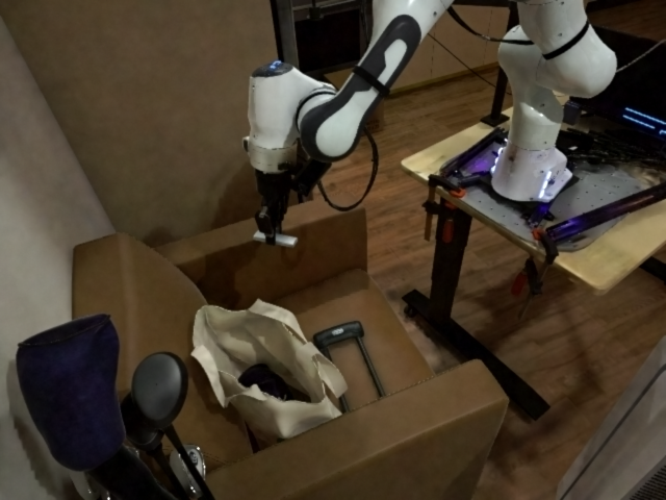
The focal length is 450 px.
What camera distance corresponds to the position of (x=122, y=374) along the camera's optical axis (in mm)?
770

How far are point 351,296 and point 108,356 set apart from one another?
34.50 inches

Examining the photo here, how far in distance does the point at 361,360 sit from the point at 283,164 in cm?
60.2

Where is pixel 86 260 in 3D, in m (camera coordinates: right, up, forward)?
(-0.544, -0.024, 0.992)

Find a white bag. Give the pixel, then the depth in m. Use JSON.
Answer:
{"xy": [242, 333], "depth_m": 1.058}

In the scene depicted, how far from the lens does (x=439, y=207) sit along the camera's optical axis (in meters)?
1.31

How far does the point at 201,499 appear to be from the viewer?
2.166 ft

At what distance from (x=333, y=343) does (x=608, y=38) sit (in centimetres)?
108.7

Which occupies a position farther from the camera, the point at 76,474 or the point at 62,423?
the point at 76,474

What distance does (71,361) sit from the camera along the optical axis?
20.15 inches

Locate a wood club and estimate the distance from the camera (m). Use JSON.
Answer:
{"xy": [169, 389], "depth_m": 0.571}

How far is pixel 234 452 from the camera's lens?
2.874ft

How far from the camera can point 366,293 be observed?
1371mm

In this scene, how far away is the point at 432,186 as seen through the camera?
50.51 inches

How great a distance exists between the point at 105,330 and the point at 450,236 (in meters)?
1.02

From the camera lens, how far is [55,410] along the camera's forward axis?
1.590 ft

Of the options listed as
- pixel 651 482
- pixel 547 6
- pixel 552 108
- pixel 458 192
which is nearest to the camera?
pixel 651 482

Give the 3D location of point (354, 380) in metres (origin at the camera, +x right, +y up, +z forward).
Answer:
(0.055, -0.335, 1.150)

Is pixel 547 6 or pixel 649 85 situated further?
pixel 649 85
